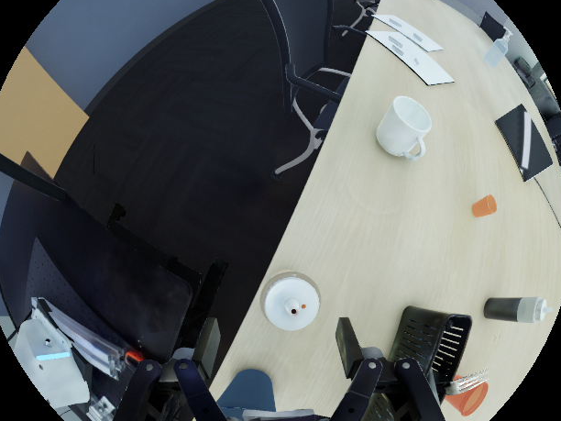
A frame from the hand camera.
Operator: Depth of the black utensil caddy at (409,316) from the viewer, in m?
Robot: Looks like 0.242 m.
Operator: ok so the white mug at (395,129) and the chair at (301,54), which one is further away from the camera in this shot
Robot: That's the chair.
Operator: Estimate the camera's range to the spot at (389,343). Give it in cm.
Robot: 25.4 cm from the camera.
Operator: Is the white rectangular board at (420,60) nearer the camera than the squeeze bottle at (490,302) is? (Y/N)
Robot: N
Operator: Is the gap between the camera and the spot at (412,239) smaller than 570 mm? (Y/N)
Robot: Y
